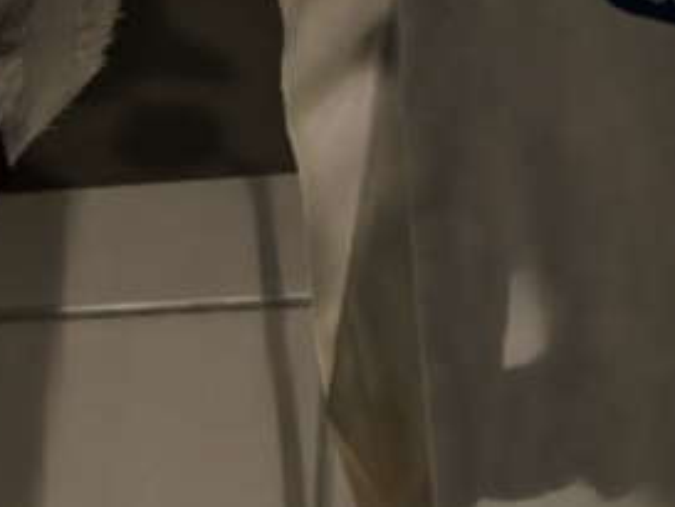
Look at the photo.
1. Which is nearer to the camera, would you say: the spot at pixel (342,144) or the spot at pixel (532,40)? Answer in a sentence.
When the spot at pixel (342,144) and the spot at pixel (532,40) are compared by distance to the camera, the closer is the spot at pixel (532,40).
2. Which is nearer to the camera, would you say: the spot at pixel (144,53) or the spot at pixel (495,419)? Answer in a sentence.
When the spot at pixel (144,53) and the spot at pixel (495,419) are compared by distance to the camera, the closer is the spot at pixel (495,419).
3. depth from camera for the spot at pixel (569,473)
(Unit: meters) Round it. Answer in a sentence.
The range from the camera to the spot at pixel (569,473) is 0.16 metres.
